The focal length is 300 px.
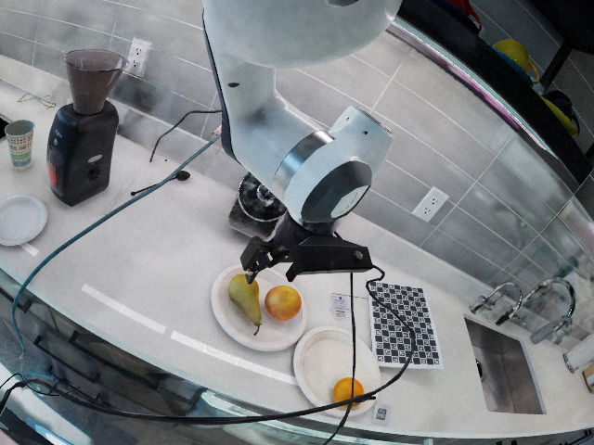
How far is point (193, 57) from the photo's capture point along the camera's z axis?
0.703 meters

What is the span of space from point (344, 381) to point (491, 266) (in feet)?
2.671

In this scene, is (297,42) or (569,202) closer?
(297,42)

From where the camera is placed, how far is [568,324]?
45.55 inches

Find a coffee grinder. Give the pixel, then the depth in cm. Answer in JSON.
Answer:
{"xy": [85, 141], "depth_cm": 49.1}

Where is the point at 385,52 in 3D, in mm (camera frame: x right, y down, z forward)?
(222, -428, 646)

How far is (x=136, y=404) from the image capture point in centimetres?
73.2

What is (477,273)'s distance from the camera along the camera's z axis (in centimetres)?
101.3

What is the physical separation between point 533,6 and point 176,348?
1.180 meters

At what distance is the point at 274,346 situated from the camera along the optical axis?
0.556 m

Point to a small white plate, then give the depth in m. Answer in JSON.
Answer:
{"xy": [26, 219], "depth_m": 0.474}

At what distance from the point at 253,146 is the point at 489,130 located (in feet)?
2.437

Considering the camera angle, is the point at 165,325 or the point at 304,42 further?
the point at 165,325

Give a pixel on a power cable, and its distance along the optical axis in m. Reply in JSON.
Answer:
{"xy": [215, 138], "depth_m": 0.678}

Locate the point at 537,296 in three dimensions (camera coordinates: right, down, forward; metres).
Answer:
(1.125, 0.345, 1.052)

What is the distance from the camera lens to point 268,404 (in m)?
0.491

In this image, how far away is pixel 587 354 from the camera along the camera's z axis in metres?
1.015

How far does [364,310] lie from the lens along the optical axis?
780 millimetres

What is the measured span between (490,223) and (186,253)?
95.1 centimetres

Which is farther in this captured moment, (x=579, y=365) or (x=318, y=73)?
(x=579, y=365)
